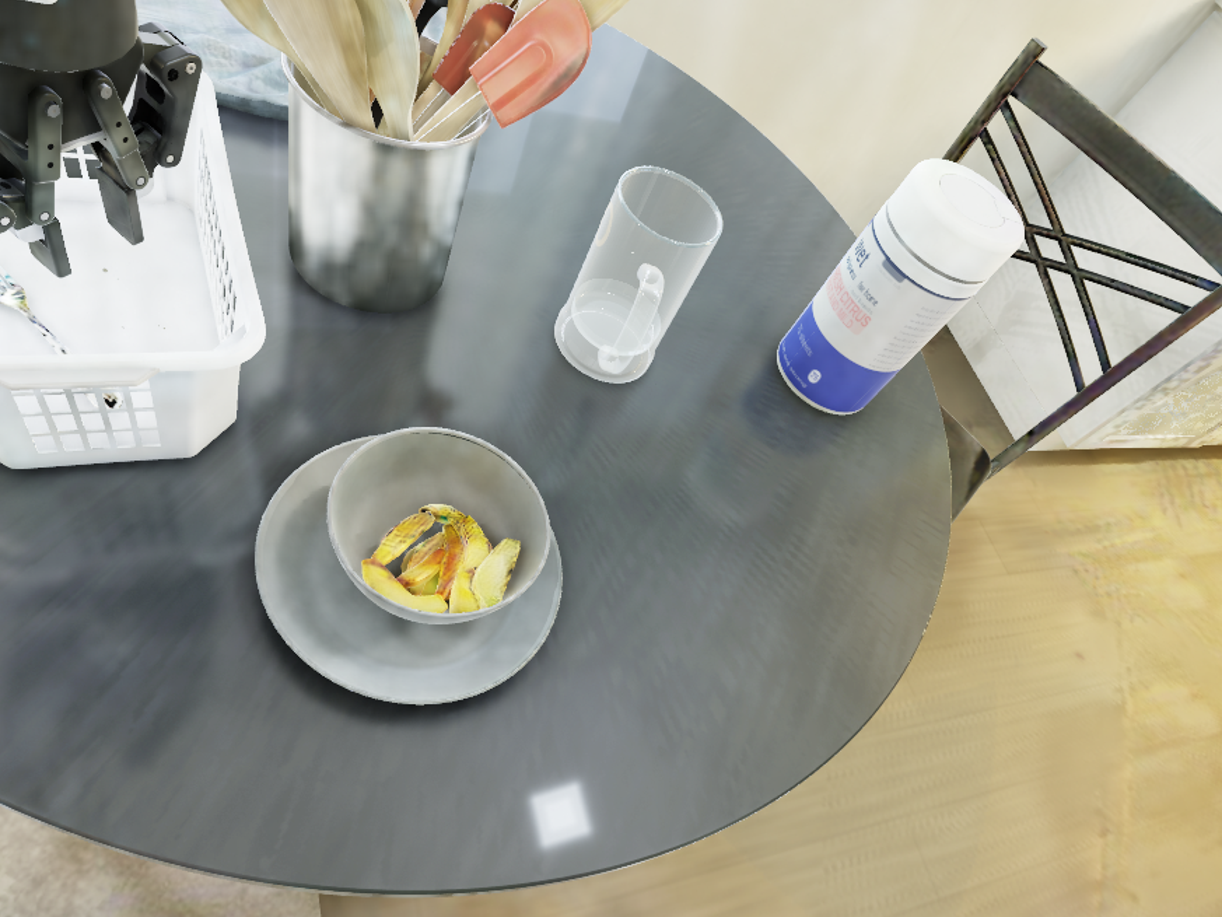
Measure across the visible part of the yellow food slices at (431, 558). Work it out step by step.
Real span ≈ 8.4 cm
Opposite edges: (385, 535), (503, 594)
Span in the image = sqrt((503 - 385)^2 + (594 - 535)^2) = 132 px
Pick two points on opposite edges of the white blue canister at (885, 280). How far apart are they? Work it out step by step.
Real span ≈ 10.5 cm
Opposite edges: (850, 247), (939, 330)
Span in the image = sqrt((939 - 850)^2 + (330 - 247)^2) = 122 px
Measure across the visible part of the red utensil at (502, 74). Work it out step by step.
Real span ≈ 5.2 cm
Opposite edges: (484, 54), (535, 111)
Span in the image = sqrt((535 - 484)^2 + (111 - 54)^2) = 76 px
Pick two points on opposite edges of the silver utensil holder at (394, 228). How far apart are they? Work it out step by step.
Real span ≈ 12.5 cm
Opposite edges: (288, 172), (458, 220)
Span in the image = sqrt((458 - 288)^2 + (220 - 172)^2) = 177 px
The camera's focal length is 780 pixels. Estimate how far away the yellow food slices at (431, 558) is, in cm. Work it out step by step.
Depth = focal length * real span / span in the image = 780 * 8.4 / 132 = 49.6 cm
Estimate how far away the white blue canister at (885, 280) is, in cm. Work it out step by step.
Depth = focal length * real span / span in the image = 780 * 10.5 / 122 = 67.1 cm
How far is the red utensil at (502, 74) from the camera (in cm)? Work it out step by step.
Depth = focal length * real span / span in the image = 780 * 5.2 / 76 = 53.4 cm
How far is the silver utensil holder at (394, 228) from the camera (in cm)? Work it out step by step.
Depth = focal length * real span / span in the image = 780 * 12.5 / 177 = 55.1 cm
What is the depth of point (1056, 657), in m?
1.81
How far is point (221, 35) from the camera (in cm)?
73.4
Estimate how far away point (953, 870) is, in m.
1.45
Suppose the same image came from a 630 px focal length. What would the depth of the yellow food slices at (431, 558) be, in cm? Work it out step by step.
Depth = focal length * real span / span in the image = 630 * 8.4 / 132 = 40.1 cm
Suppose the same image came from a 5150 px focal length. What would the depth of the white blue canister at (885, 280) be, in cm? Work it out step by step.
Depth = focal length * real span / span in the image = 5150 * 10.5 / 122 = 443.2 cm
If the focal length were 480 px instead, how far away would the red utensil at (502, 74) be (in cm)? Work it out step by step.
Depth = focal length * real span / span in the image = 480 * 5.2 / 76 = 32.8 cm
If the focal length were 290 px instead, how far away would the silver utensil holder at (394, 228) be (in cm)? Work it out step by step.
Depth = focal length * real span / span in the image = 290 * 12.5 / 177 = 20.5 cm
